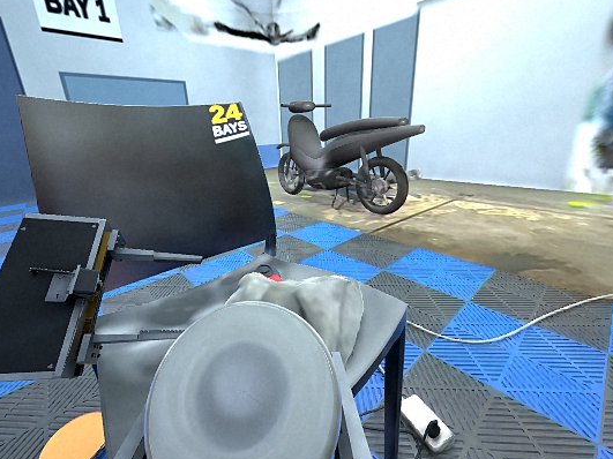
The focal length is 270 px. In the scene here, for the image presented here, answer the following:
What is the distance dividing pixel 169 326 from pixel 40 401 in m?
0.732

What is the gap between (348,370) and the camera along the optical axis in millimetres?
357

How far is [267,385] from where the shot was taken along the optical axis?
0.264ft

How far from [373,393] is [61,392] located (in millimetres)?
952

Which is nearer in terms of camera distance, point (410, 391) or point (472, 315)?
point (410, 391)

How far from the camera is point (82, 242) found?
11.01 inches

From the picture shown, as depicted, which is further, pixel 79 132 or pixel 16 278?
pixel 79 132

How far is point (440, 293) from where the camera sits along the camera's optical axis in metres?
1.291

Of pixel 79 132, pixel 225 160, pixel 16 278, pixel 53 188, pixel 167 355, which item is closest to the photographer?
pixel 167 355

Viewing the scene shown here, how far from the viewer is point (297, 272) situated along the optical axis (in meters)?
0.591

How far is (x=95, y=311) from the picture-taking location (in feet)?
0.899

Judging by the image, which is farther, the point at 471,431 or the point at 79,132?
the point at 471,431

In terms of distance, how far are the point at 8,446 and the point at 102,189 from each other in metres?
0.769

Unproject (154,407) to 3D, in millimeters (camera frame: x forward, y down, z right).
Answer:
(75, 50, -43)

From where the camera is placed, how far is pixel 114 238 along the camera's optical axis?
0.295m

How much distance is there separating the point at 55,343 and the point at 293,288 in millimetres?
293

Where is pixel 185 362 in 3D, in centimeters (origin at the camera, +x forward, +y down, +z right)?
(8.2, 4.1, -3.8)

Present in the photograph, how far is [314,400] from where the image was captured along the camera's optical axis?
7.9cm

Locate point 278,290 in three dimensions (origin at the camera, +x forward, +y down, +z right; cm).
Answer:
(44.3, 9.8, -4.7)

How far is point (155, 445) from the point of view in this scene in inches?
2.76

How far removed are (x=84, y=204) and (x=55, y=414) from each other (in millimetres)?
722

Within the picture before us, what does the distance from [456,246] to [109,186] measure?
1877mm

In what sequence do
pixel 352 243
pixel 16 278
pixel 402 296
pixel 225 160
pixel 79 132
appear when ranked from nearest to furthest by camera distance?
pixel 16 278 → pixel 79 132 → pixel 225 160 → pixel 402 296 → pixel 352 243
